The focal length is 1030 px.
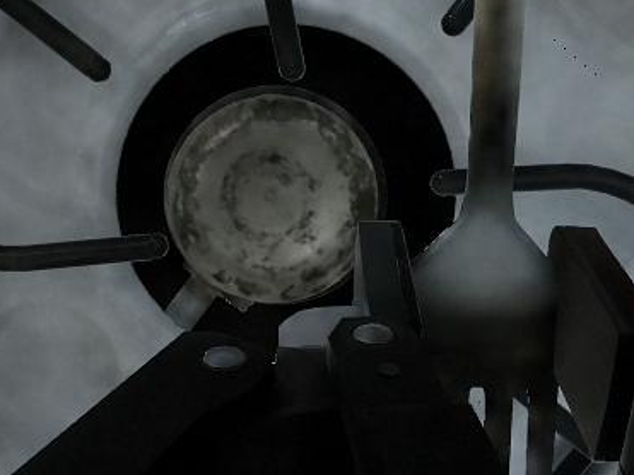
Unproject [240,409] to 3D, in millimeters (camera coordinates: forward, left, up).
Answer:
(115, 9, -19)

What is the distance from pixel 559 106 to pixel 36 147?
155 mm

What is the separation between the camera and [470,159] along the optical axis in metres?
0.155

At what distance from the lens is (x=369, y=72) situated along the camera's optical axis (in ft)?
1.172

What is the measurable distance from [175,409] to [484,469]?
0.035 meters

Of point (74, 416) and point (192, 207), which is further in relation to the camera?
point (74, 416)

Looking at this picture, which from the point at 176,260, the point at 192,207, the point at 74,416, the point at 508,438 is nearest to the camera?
the point at 508,438

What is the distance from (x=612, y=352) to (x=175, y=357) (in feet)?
0.196

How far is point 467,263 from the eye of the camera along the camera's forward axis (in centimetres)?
16.3

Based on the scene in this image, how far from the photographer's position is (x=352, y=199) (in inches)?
11.47

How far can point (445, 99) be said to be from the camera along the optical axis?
0.991 feet

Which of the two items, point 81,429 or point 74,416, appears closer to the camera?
point 81,429

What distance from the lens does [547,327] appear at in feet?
0.542

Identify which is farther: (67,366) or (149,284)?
(149,284)

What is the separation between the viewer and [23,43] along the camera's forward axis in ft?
0.972

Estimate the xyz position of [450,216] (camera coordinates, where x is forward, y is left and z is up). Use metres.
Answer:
(0.366, -0.048, 0.008)

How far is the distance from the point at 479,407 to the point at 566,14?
0.122 meters

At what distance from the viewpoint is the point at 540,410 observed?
166 mm

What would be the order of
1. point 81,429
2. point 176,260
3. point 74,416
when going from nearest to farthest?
point 81,429
point 74,416
point 176,260

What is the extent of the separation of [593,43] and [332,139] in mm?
84

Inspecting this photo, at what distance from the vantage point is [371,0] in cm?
30.0

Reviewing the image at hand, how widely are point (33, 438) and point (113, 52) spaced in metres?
0.120

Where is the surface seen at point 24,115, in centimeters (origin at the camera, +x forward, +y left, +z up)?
(29.9, 8.5, 3.5)
